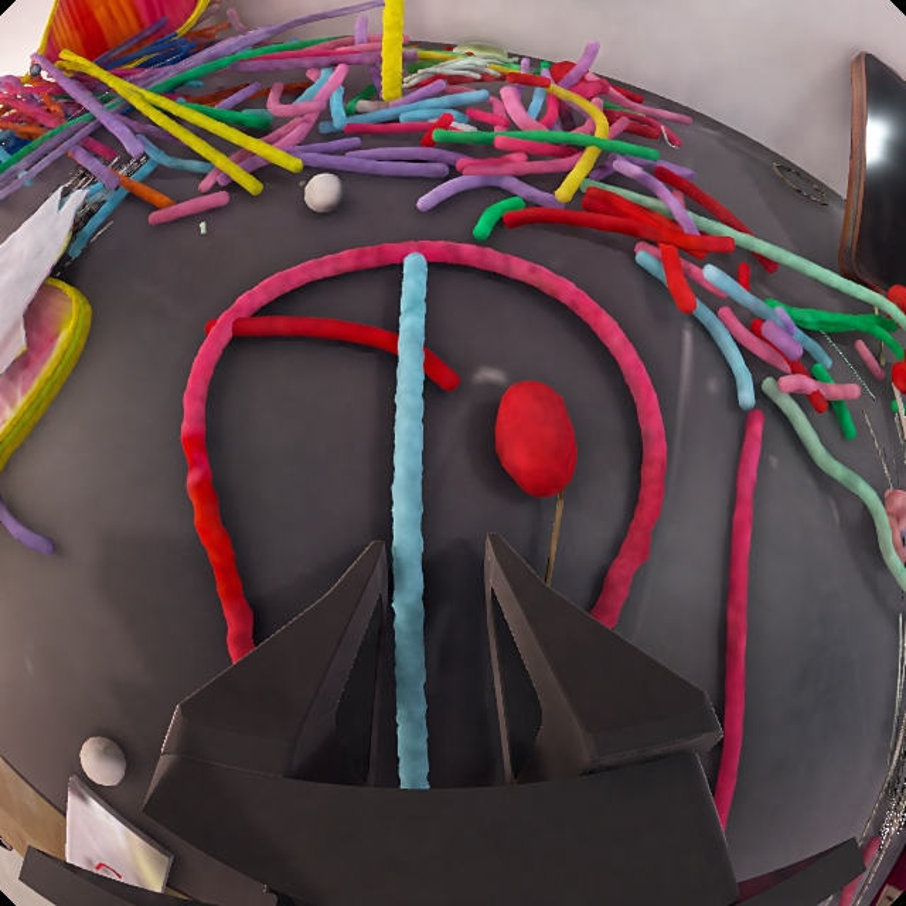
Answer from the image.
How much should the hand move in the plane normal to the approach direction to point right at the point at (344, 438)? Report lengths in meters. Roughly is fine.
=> The sideways and vertical offset from the gripper's axis to the point at (344, 438) is 0.03 meters left and 0.02 meters up.
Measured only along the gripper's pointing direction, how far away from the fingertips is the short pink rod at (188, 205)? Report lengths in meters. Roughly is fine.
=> Still 0.11 meters.
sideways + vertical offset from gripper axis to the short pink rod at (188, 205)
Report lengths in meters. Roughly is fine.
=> Move the gripper 0.11 meters left and 0.11 meters up.
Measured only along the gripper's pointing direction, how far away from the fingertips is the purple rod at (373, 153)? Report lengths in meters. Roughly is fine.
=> Still 0.12 meters.
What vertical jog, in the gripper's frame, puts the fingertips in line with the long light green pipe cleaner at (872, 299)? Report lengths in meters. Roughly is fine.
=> Go 0.08 meters up.
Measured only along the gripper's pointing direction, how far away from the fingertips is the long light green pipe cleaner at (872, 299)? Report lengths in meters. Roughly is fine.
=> Still 0.05 meters.
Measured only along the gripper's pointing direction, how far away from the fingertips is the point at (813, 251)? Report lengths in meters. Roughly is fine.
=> Still 0.12 meters.
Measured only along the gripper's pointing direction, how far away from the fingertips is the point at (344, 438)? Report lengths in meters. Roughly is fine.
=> Still 0.03 meters.
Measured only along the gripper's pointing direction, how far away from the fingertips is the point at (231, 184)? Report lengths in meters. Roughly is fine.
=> Still 0.12 meters.
